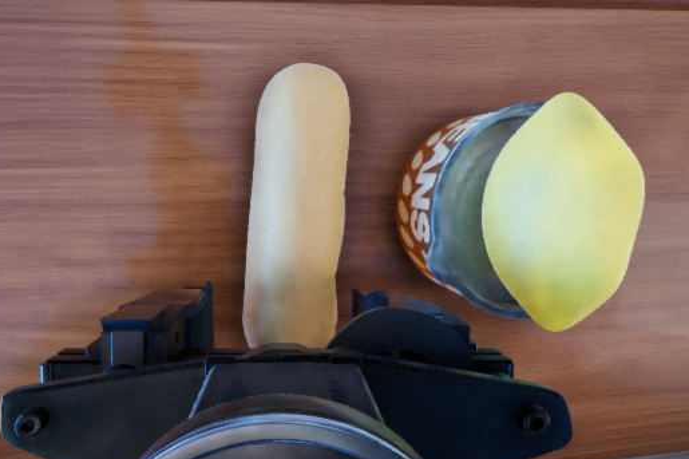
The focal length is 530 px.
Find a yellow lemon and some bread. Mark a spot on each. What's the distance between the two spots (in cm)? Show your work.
Yellow lemon: pixel (550, 254), depth ~ 13.1 cm
Bread: pixel (289, 249), depth ~ 14.9 cm
Offset in the image plane ~ 6.5 cm
Depth offset = 14.9 - 13.1 = 1.8 cm
Straight-line distance = sqrt(offset in the image plane**2 + depth offset**2) = sqrt(6.5**2 + 1.8**2) = 6.7 cm
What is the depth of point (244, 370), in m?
0.089
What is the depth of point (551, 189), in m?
0.129
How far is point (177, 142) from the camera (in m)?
0.171
